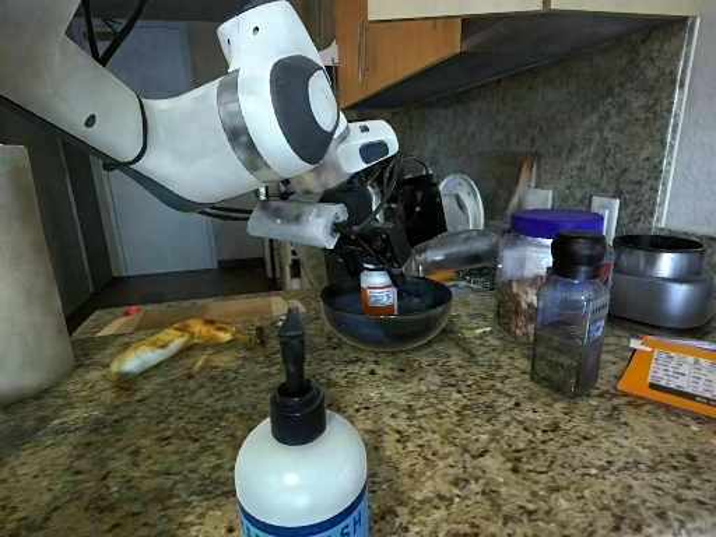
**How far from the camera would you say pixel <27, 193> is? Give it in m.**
0.465

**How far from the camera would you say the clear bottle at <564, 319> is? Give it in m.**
0.427

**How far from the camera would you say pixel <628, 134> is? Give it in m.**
0.842

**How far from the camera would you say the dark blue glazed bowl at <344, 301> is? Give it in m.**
0.656

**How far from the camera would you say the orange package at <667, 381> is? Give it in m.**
0.436

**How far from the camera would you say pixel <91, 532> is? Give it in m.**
0.303

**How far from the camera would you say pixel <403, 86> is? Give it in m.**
1.390

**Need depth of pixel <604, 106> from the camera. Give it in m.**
0.892

